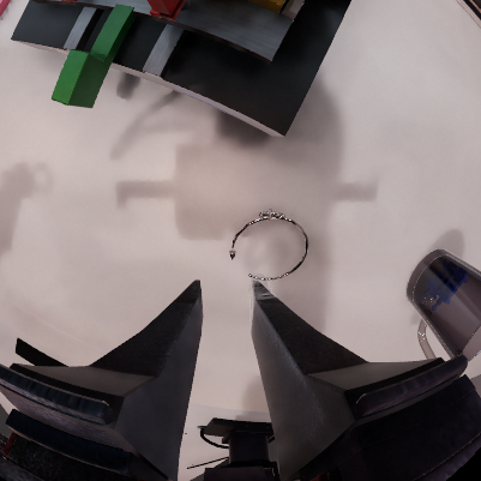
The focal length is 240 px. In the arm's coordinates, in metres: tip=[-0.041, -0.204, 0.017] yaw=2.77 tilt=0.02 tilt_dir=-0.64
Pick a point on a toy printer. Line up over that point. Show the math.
Toy printer: at (202, 30)
Where the gripper would land: (226, 230)
Error right in the picture ≈ -0.010 m
Error up in the picture ≈ 0.112 m
Picture right, in the arm's axes = (cos(yaw), sin(yaw)) = (cos(2.77), sin(2.77)) = (-0.932, 0.363)
Picture up, in the arm's axes = (-sin(yaw), cos(yaw)) = (-0.363, -0.932)
Move = error right · picture right + error up · picture up = -0.010 · (-0.932, 0.363) + 0.112 · (-0.363, -0.932) = (-0.031, -0.108) m
New position = tip + move = (-0.041, -0.204) + (-0.031, -0.108) = (-0.072, -0.312) m
Distance to move = √((-0.031)² + (-0.108)²) = 0.112 m
Lined up before moving (within 0.02 m)? 0.112 ≥ 0.02, so no
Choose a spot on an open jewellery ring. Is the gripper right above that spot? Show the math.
Open jewellery ring: at (270, 215)
Where the gripper would land: (226, 230)
Error right in the picture ≈ 0.028 m
Error up in the picture ≈ 0.015 m
Picture right, in the arm's axes = (cos(yaw), sin(yaw)) = (cos(2.77), sin(2.77)) = (-0.932, 0.363)
Picture up, in the arm's axes = (-sin(yaw), cos(yaw)) = (-0.363, -0.932)
Move = error right · picture right + error up · picture up = 0.028 · (-0.932, 0.363) + 0.015 · (-0.363, -0.932) = (-0.032, -0.004) m
New position = tip + move = (-0.041, -0.204) + (-0.032, -0.004) = (-0.073, -0.208) m
Distance to move = √((-0.032)² + (-0.004)²) = 0.032 m
Lined up (within 0.02 m)? 0.032 ≥ 0.02, so no
